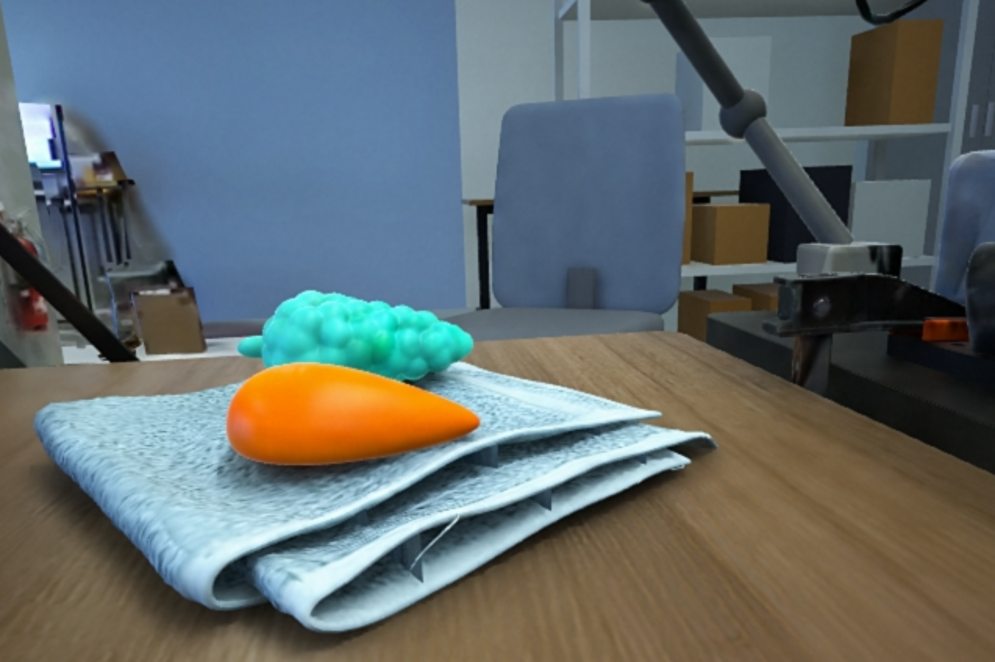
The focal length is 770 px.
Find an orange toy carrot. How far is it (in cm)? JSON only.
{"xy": [392, 411], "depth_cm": 21.7}
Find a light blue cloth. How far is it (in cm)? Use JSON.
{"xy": [358, 526], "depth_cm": 19.5}
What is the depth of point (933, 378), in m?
0.337
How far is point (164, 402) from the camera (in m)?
0.297
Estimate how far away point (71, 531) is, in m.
0.225
